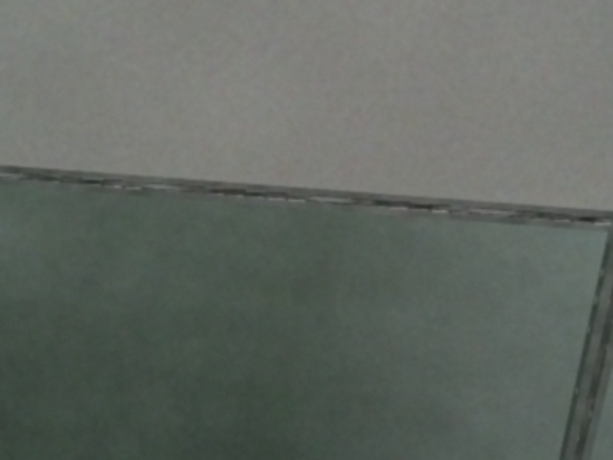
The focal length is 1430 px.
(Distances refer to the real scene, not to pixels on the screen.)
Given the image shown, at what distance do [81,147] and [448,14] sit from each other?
1.292 ft

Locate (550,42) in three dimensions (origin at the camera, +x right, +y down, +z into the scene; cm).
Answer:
(22.2, -17.0, 130.1)

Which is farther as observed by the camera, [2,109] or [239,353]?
[239,353]

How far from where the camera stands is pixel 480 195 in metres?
1.42

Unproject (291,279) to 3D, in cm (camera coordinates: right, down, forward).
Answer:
(-2.5, 8.2, 239.1)

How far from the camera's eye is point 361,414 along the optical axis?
7.123 feet

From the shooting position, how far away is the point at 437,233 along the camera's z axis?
98.18 inches

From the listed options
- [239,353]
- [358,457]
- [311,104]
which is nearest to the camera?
[311,104]

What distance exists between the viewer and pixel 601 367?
1.59 m

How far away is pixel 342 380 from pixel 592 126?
950 millimetres

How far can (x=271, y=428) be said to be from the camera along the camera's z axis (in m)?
2.14

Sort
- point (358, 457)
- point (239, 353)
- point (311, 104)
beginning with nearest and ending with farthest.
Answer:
point (311, 104)
point (358, 457)
point (239, 353)

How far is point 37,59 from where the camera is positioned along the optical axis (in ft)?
4.45

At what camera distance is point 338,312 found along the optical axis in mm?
2336

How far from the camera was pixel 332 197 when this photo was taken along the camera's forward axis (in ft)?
4.79

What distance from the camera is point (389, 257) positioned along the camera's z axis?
96.09 inches

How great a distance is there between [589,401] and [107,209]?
113.1cm

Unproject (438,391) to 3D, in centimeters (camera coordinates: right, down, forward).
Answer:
(20.3, 24.6, 221.3)

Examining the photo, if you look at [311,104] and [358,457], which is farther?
[358,457]

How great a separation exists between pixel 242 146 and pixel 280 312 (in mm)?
951

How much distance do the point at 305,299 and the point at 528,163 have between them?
1003mm

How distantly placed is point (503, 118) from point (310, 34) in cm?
20.3
